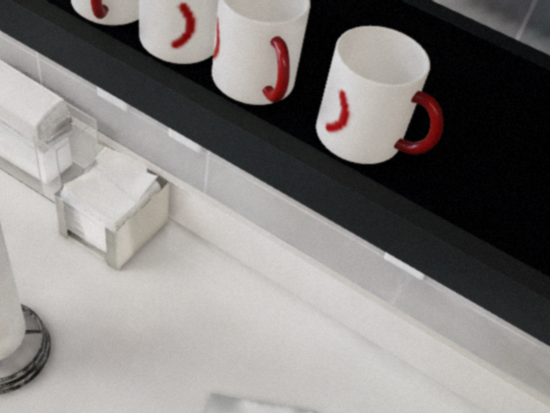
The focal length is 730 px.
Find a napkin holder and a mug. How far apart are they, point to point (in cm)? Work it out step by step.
Napkin holder: pixel (119, 239), depth ≈ 129.6 cm
Mug: pixel (367, 127), depth ≈ 63.7 cm
Difference across the image ≈ 36.2 cm
Depth difference = 129.6 - 63.7 = 65.9 cm
Distance = √(difference across the image² + depth difference²) = √(36.2² + 65.9²) = 75.2 cm
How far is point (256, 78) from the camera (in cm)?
67.8
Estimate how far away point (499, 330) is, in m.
1.15
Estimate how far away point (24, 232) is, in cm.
138.2
